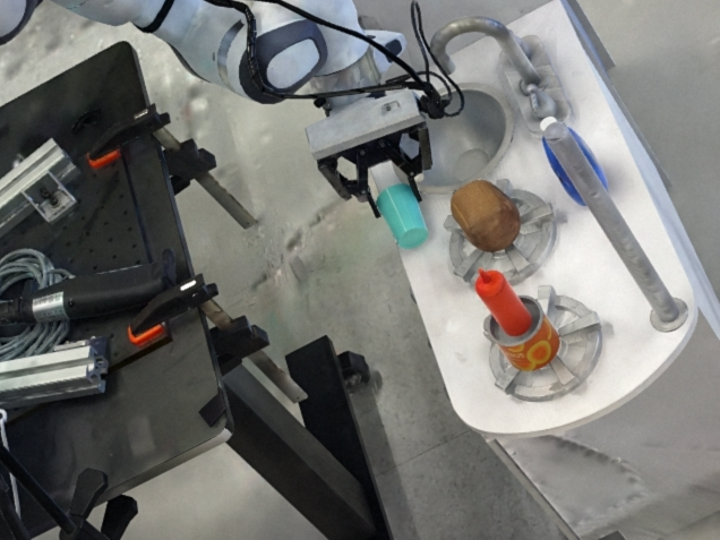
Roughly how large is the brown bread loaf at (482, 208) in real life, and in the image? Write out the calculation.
Physical size ≈ 8.6 cm
Edges: (466, 184), (507, 246)
Apparent size = sqrt((507 - 466)^2 + (246 - 184)^2) = 74 px
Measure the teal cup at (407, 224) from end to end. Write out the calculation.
Physical size ≈ 7.9 cm
Edges: (389, 186), (417, 246)
Apparent size = sqrt((417 - 389)^2 + (246 - 186)^2) = 66 px
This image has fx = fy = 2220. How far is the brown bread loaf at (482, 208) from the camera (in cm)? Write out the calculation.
Depth = focal length * physical size / apparent size = 2220 * 8.6 / 74 = 258.0 cm
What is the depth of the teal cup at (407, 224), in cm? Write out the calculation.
Depth = focal length * physical size / apparent size = 2220 * 7.9 / 66 = 265.7 cm
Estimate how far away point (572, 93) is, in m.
2.691
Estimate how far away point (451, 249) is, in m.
2.631
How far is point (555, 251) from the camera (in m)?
2.574
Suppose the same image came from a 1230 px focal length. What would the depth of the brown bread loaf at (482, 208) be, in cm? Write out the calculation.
Depth = focal length * physical size / apparent size = 1230 * 8.6 / 74 = 142.9 cm
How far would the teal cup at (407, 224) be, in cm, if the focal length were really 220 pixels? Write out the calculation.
Depth = focal length * physical size / apparent size = 220 * 7.9 / 66 = 26.3 cm
